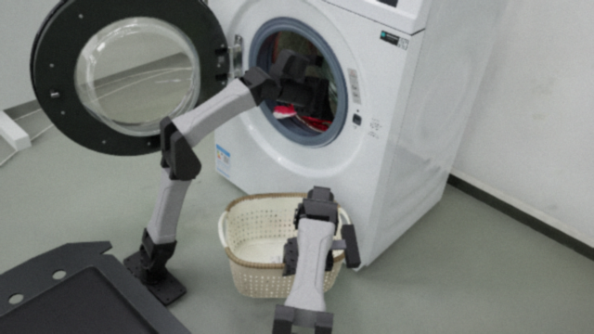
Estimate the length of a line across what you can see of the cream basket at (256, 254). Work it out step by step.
Physical size ≈ 25.9 cm
Opposite edges: (249, 296), (265, 193)
Size in pixels = √((265 - 249)² + (296 - 193)²) = 104 px
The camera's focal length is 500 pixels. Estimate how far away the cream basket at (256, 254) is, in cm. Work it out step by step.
Depth = focal length × physical size / size in pixels = 500 × 25.9 / 104 = 124.5 cm
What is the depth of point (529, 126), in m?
1.51
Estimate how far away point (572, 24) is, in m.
1.31
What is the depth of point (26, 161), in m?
1.68
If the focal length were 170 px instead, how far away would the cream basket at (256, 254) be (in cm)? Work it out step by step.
Depth = focal length × physical size / size in pixels = 170 × 25.9 / 104 = 42.3 cm
